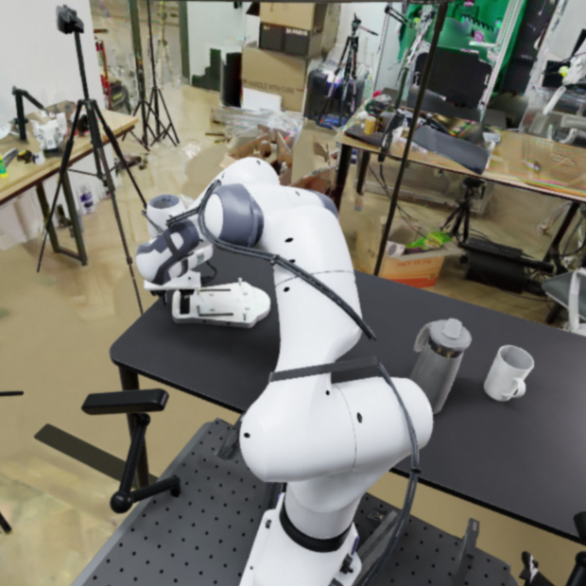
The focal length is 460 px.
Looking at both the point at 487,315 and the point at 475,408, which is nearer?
the point at 475,408

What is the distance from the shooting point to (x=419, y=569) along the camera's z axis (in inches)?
32.45

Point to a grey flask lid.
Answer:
[456,338]

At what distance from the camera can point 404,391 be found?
0.58m

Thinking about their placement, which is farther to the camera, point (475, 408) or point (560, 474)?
point (475, 408)

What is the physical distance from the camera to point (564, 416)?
114.1cm

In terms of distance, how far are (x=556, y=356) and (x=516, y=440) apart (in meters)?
0.38

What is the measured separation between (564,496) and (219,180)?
0.96 m

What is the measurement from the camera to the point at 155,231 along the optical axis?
1.05 metres

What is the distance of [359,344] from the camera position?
1.27 metres

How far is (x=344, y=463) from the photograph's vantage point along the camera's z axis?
21.60 inches

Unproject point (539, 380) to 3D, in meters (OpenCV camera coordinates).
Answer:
(0.666, 0.236, 1.231)

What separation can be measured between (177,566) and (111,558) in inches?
4.58

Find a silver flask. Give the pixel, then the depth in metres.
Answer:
(435,382), 1.026 metres

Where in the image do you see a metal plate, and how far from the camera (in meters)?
(246,313), 1.263 meters

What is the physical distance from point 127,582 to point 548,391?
1.07m

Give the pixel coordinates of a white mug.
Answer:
[519,367]

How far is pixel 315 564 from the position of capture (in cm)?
67.9

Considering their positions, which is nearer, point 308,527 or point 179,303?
point 308,527

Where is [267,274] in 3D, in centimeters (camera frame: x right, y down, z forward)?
(-8.2, -6.0, 148.9)

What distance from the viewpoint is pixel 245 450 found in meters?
0.55
